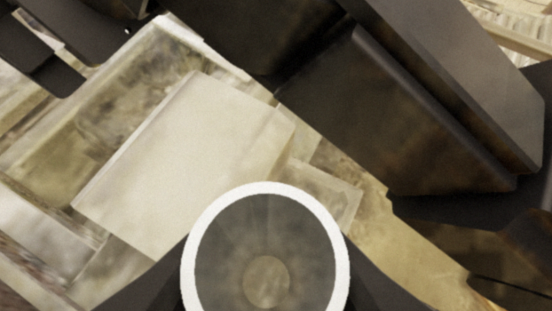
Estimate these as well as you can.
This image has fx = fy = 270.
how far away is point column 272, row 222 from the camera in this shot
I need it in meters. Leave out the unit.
0.119
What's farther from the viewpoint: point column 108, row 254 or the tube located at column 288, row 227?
point column 108, row 254
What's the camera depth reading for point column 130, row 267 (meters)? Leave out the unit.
0.202
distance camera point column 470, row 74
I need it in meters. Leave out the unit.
0.101
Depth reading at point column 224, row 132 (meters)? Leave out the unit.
0.207
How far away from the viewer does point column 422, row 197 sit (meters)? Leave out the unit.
0.161
